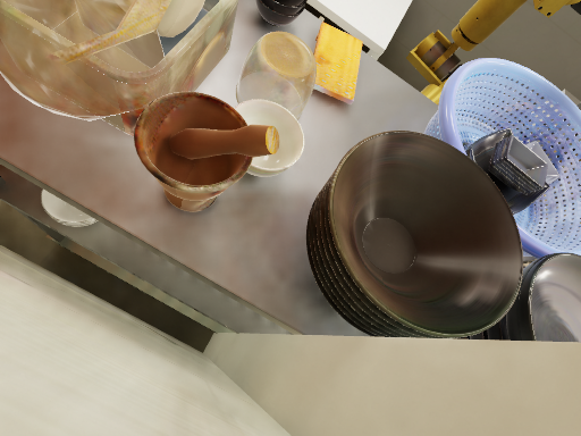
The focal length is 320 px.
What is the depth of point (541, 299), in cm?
42.4
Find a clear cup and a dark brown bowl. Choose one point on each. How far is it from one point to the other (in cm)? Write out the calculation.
Clear cup: at (291, 76), depth: about 46.9 cm
Dark brown bowl: at (394, 183), depth: about 42.7 cm
Gap in the image plane: about 21.3 cm
Depth gap = 46.9 - 42.7 = 4.2 cm
Distance = sqrt(gap in the image plane^2 + depth gap^2) = sqrt(21.3^2 + 4.2^2) = 21.7 cm
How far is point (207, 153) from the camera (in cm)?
37.3
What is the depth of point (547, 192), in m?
0.687
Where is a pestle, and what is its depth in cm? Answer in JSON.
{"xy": [253, 139], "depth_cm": 33.2}
